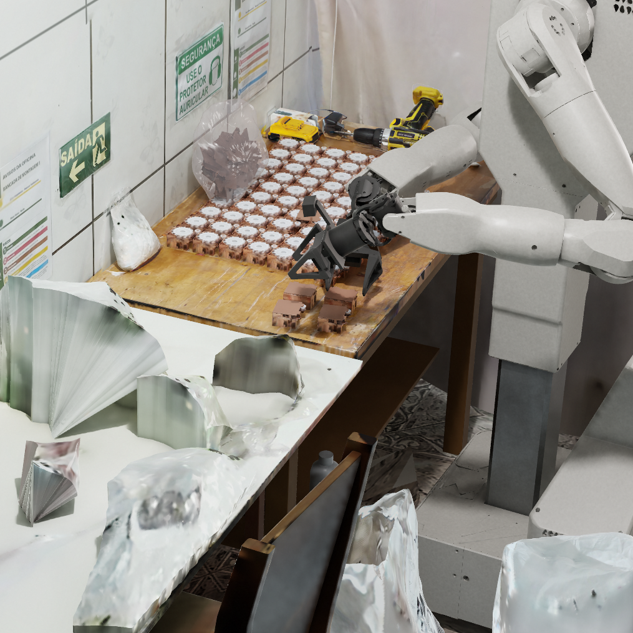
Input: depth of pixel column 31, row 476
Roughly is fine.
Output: 3.1 metres
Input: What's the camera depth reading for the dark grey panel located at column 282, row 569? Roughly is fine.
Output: 3.1 metres
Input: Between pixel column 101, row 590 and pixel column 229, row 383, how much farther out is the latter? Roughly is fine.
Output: 0.7 metres
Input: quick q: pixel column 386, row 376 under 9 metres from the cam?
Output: yes
